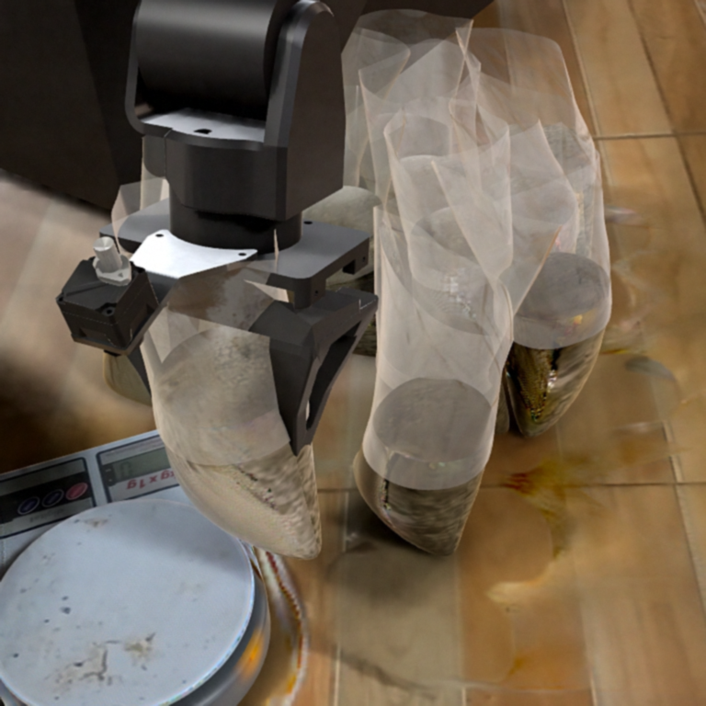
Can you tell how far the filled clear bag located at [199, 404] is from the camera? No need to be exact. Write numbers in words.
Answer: forty-eight centimetres
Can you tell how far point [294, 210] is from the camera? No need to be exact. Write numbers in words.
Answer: forty-five centimetres
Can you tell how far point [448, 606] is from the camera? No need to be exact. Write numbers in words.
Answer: sixty-one centimetres
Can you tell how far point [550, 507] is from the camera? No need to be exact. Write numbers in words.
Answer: sixty-six centimetres
